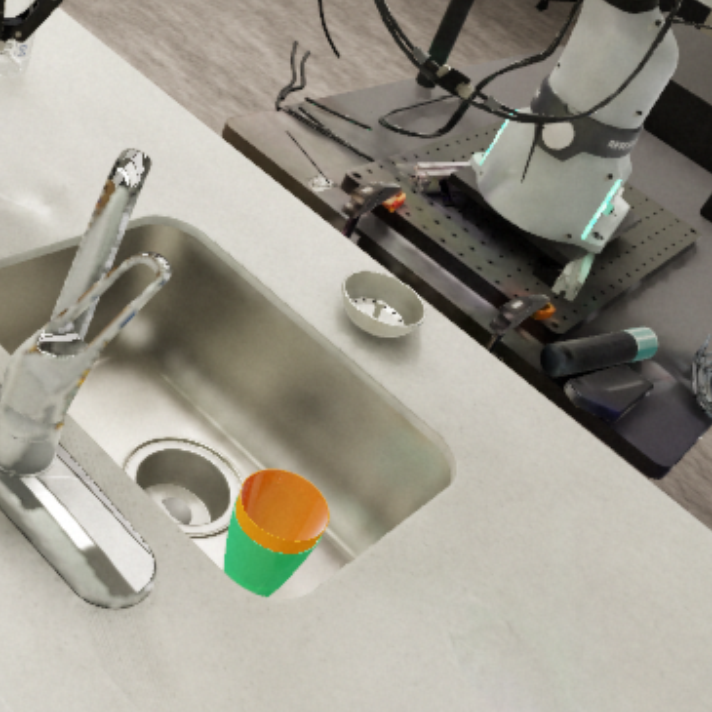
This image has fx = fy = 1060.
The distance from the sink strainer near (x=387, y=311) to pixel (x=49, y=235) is 32 centimeters.
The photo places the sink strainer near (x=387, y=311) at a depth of 102 centimeters.
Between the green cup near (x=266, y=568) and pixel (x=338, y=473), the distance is 16 centimeters.
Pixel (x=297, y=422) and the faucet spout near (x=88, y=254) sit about 34 centimeters from each other.
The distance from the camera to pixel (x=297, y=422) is 100 centimeters.
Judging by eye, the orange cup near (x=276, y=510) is 91 centimeters from the camera.
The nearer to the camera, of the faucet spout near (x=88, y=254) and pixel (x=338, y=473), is the faucet spout near (x=88, y=254).
